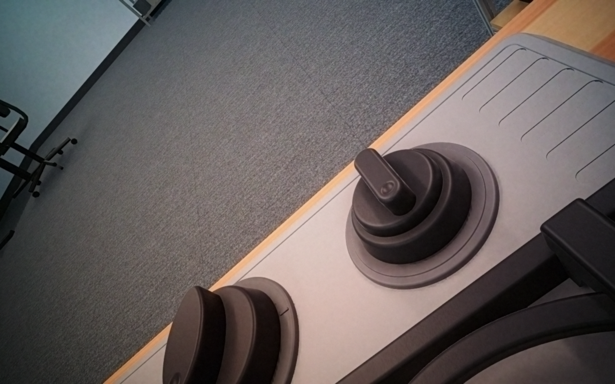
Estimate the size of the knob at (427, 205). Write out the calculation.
True size ≈ 3.2 cm
Opposite edges: (351, 205), (470, 206)
Size in pixels = √((470 − 351)² + (206 − 205)²) = 119 px
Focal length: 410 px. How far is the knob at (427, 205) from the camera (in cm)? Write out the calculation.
Distance = focal length × true size ÷ size in pixels = 410 × 3.2 ÷ 119 = 11.0 cm
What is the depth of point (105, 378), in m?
1.26
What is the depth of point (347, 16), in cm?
149.7
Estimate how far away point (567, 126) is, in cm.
10.5
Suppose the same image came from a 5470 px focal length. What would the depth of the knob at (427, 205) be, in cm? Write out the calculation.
Distance = focal length × true size ÷ size in pixels = 5470 × 3.2 ÷ 119 = 147.1 cm
